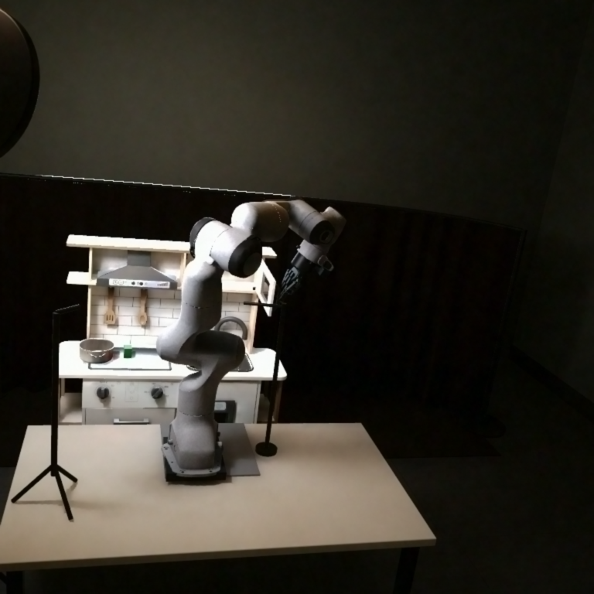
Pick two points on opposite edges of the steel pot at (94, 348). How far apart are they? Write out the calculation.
Real span ≈ 11.2 cm
Edge pixels: (79, 350), (113, 350)
Span in the image = 113 − 79 = 34 px
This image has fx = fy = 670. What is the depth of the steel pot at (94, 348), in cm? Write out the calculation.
Distance from the camera = focal length × real span ÷ span in the image = 670 × 11.2 ÷ 34 = 220.7 cm
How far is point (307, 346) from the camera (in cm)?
349.3
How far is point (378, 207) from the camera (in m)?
3.30
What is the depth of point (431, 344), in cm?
351.5
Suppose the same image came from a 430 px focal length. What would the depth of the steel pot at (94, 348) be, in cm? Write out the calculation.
Distance from the camera = focal length × real span ÷ span in the image = 430 × 11.2 ÷ 34 = 141.6 cm
